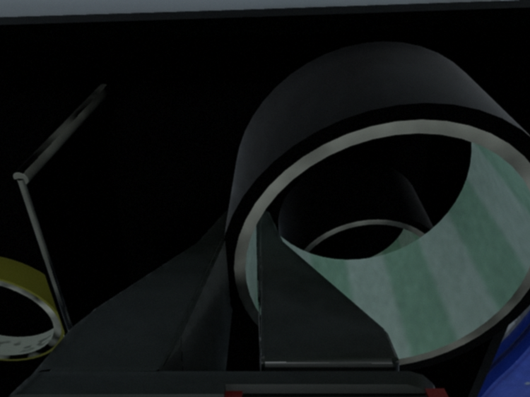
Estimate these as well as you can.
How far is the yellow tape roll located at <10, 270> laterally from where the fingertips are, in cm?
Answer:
left by 15.4 centimeters
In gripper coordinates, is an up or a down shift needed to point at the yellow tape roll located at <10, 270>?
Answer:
down
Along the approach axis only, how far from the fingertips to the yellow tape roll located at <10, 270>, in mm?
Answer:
122 millimeters
